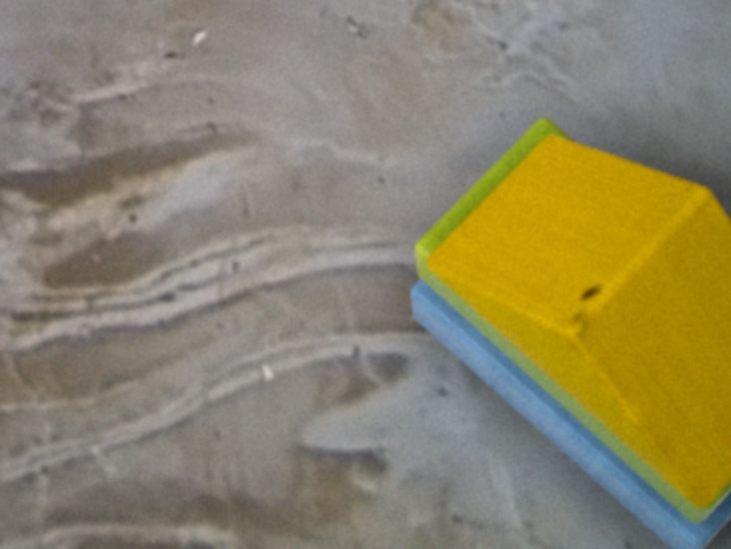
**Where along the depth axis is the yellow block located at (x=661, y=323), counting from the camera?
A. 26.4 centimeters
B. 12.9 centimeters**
A

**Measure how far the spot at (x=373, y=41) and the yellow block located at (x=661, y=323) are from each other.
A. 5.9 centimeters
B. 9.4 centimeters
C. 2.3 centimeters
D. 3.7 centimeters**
B

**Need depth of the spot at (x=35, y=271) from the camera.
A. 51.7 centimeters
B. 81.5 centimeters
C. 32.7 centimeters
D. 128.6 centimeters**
C

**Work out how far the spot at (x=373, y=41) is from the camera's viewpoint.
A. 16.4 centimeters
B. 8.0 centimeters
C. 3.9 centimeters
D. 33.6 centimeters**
D

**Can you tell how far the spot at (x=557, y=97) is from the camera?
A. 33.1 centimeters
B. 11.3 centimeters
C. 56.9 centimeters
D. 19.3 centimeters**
A

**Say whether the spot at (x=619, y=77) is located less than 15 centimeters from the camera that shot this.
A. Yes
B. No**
B

